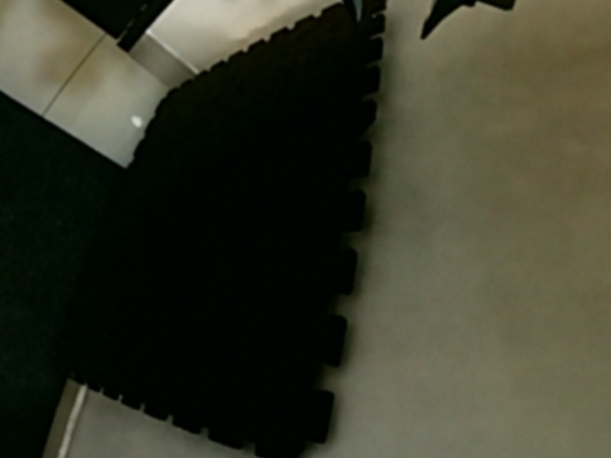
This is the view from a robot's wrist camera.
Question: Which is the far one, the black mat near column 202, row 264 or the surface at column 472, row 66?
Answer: The black mat near column 202, row 264.

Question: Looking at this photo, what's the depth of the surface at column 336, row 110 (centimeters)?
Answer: 45.6 cm.

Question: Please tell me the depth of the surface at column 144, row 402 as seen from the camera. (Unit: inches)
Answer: 16.5 in.

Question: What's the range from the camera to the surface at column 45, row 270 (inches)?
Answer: 27.3 in.

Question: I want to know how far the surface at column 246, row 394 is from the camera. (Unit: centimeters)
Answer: 33.5 cm.

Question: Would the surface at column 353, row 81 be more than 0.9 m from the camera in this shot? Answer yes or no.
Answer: No.

